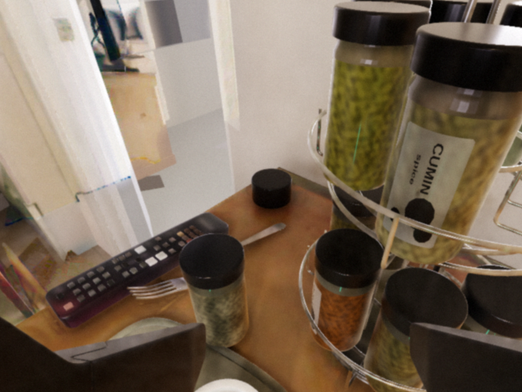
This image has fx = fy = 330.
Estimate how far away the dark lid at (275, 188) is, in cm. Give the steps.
True size ≈ 5.1 cm
Opposite edges: (251, 188), (291, 188)
Apparent size = 291 − 251 = 40 px
Distance = focal length × true size / apparent size = 330 × 5.1 / 40 = 42.1 cm
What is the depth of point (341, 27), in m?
0.15
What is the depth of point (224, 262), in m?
0.22
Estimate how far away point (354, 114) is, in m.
0.17
